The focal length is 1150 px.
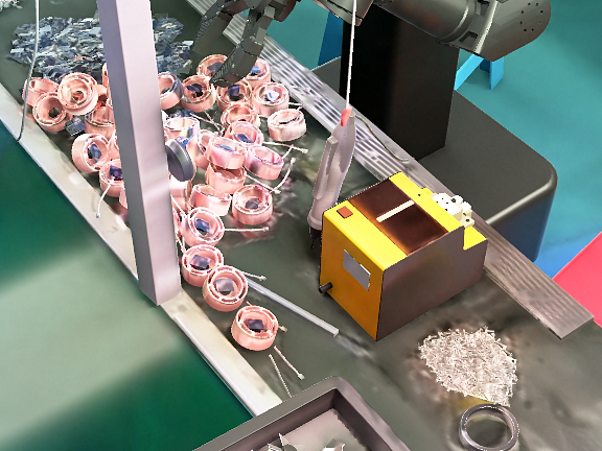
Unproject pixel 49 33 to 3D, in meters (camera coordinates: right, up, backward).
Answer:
(-0.416, 0.317, -1.899)

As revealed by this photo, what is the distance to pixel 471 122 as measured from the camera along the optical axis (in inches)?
94.21

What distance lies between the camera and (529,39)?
1.632 meters

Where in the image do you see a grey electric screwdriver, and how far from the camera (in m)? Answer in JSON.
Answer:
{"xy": [327, 188], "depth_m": 1.461}

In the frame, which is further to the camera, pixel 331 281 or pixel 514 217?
pixel 514 217

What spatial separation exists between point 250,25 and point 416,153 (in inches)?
29.78

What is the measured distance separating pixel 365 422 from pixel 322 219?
31.2 cm

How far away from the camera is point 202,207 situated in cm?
158.8

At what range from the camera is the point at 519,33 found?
1.614 metres

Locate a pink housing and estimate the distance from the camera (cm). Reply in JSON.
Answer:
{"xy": [241, 332], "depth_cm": 144.2}

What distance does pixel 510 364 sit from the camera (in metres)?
1.454

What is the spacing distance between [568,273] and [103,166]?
784 millimetres

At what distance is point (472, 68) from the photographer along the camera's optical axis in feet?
9.175

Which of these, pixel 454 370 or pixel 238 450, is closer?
pixel 238 450

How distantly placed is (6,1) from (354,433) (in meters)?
1.093

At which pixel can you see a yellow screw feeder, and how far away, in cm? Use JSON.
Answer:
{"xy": [372, 268], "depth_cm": 139.1}

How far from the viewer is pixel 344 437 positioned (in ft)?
4.057

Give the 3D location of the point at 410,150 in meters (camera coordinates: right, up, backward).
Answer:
(0.214, 0.147, -2.268)

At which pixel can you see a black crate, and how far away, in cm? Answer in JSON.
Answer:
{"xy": [254, 429], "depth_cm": 120.6}

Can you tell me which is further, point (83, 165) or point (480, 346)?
point (83, 165)

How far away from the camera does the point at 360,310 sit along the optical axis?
4.813ft
